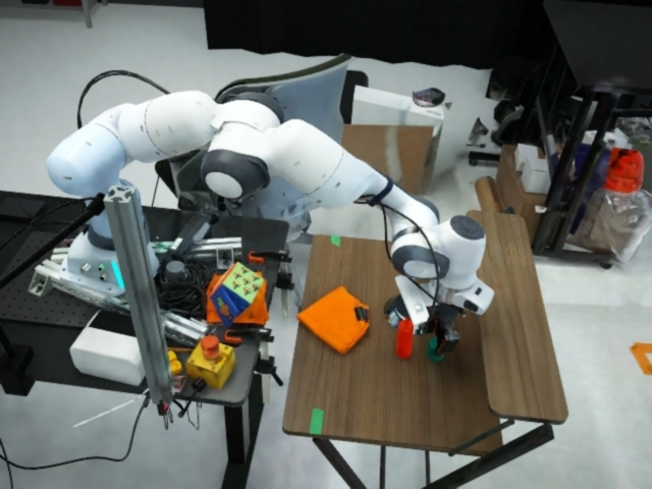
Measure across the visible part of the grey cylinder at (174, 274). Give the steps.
Physical span ≈ 6.6 cm
Opposite edges: (160, 279), (187, 270)
Apparent span = √((187 − 160)² + (279 − 270)²) = 28 px
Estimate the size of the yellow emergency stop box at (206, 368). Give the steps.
Physical span ≈ 10.9 cm
Opposite edges: (193, 389), (223, 344)
Apparent span = √((223 − 193)² + (389 − 344)²) = 54 px
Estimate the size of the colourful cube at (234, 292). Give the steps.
Physical span ≈ 11.8 cm
Opposite edges: (217, 311), (253, 272)
Apparent span = √((253 − 217)² + (311 − 272)²) = 53 px
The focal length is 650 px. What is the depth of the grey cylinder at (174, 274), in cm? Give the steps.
Depth = focal length × physical span / apparent span = 650 × 6.6 / 28 = 153.2 cm
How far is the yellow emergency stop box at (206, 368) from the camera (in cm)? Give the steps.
Depth = focal length × physical span / apparent span = 650 × 10.9 / 54 = 131.2 cm
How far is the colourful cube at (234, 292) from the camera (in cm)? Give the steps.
Depth = focal length × physical span / apparent span = 650 × 11.8 / 53 = 144.7 cm
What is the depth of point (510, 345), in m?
1.354
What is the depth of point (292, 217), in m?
2.201
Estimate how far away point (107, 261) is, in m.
1.435
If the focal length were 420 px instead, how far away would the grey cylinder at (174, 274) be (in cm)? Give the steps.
Depth = focal length × physical span / apparent span = 420 × 6.6 / 28 = 99.0 cm
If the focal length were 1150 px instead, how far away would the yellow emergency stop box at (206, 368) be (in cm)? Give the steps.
Depth = focal length × physical span / apparent span = 1150 × 10.9 / 54 = 232.1 cm
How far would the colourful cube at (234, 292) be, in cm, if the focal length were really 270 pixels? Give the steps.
Depth = focal length × physical span / apparent span = 270 × 11.8 / 53 = 60.1 cm
